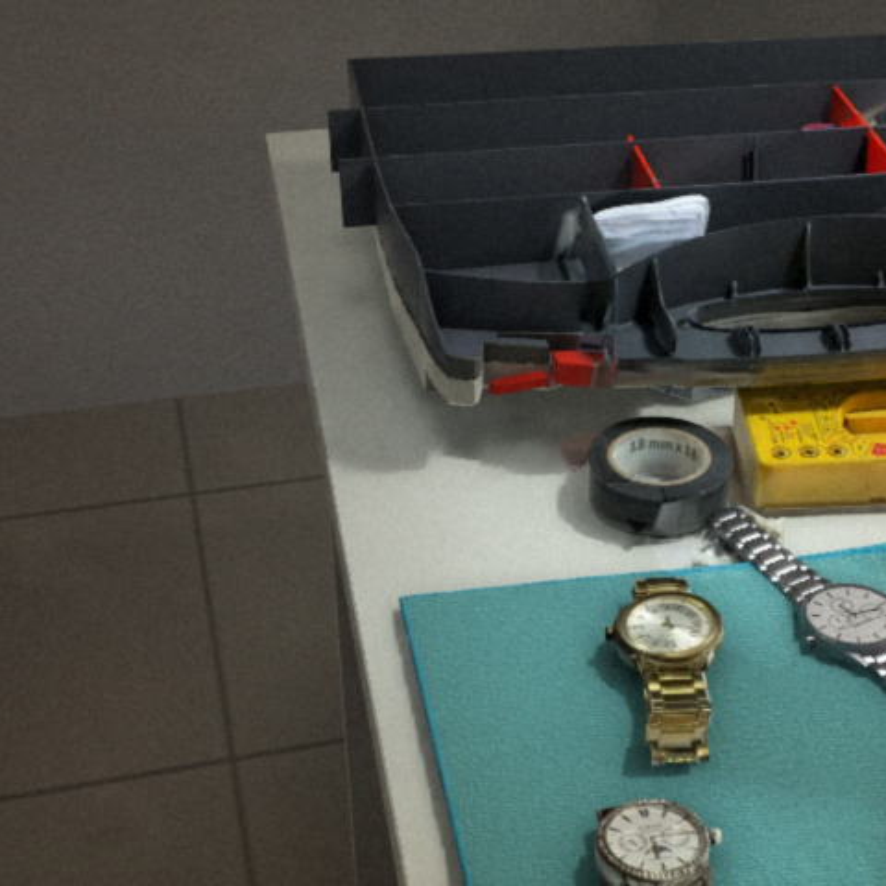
Report the point-to-point distance between the black tape roll at x=630, y=502 and the dark grey tool organizer at x=528, y=174. Best guess: 20.8 centimetres.
When you look at this picture and think about how far things are from the camera, which would you say is nearer, the dark grey tool organizer at x=528, y=174 or the gold watch at x=674, y=689? The closer one is the gold watch.
Edge to edge, how wide is the black tape roll at x=630, y=502? It's about 6.0 centimetres across.
Quick check: how far is the gold watch at x=674, y=689 from the silver watch at x=840, y=611? The distance is about 8.0 centimetres.
